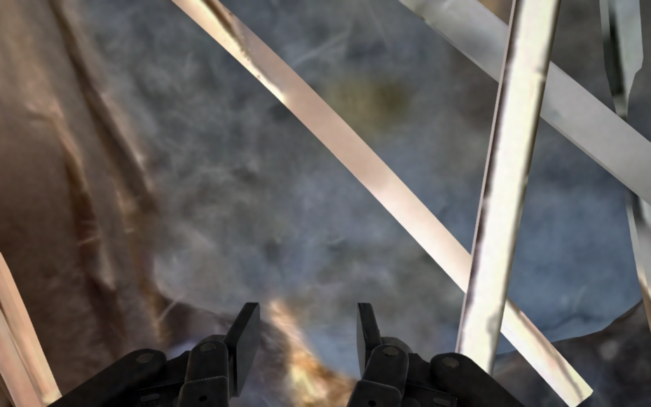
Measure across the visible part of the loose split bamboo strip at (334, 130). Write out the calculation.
Real size: about 2.2 cm
Opposite edges: (322, 143), (344, 121)
Size in pixels = sqrt((344 - 322)^2 + (143 - 121)^2) = 31 px
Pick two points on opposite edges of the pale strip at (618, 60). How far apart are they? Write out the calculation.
Real size: about 2.8 cm
Opposite edges: (604, 62), (642, 59)
Size in pixels = sqrt((642 - 604)^2 + (62 - 59)^2) = 38 px
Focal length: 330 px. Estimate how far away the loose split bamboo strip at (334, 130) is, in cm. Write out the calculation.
Depth = focal length * real size / size in pixels = 330 * 2.2 / 31 = 23.4 cm
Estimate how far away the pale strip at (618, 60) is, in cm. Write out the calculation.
Depth = focal length * real size / size in pixels = 330 * 2.8 / 38 = 24.3 cm
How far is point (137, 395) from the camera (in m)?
0.099
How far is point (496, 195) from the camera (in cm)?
23.4
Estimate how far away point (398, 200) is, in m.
0.241
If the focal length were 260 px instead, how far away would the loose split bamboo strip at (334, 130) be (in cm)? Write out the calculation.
Depth = focal length * real size / size in pixels = 260 * 2.2 / 31 = 18.5 cm
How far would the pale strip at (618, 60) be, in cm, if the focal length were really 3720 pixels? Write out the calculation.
Depth = focal length * real size / size in pixels = 3720 * 2.8 / 38 = 274.1 cm
